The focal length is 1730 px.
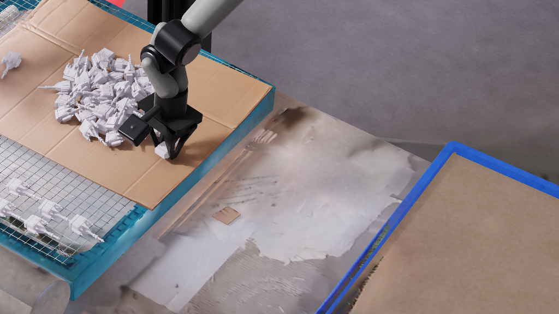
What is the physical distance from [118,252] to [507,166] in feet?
2.32

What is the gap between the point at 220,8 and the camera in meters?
2.89

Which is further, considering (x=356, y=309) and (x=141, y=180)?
(x=141, y=180)

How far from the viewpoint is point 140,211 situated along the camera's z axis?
298.2cm

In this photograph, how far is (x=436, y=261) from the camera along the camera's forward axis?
114.92 inches

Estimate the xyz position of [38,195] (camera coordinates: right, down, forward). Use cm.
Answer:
(-42.6, 6.9, 305.9)

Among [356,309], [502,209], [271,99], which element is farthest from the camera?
[271,99]

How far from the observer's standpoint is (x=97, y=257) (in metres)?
2.90

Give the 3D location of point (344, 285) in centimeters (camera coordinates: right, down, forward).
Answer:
(10.8, 21.3, 285.1)

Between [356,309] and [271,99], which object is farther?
[271,99]

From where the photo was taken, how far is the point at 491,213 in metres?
3.01

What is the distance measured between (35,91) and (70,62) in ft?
0.34

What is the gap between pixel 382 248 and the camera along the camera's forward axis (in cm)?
293.3

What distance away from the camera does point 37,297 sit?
9.065 ft

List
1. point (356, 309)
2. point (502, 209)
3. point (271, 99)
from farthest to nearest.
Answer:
1. point (271, 99)
2. point (502, 209)
3. point (356, 309)

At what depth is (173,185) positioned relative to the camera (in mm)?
3017

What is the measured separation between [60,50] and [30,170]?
0.28 m

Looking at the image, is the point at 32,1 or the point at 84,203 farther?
the point at 32,1

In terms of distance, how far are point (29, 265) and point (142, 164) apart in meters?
0.33

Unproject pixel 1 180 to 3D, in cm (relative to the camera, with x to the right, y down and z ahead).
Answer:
(-49.6, 4.1, 308.2)

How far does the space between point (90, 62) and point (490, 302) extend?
0.90 meters

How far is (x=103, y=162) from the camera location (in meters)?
3.05

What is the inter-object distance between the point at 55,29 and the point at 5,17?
0.362 ft
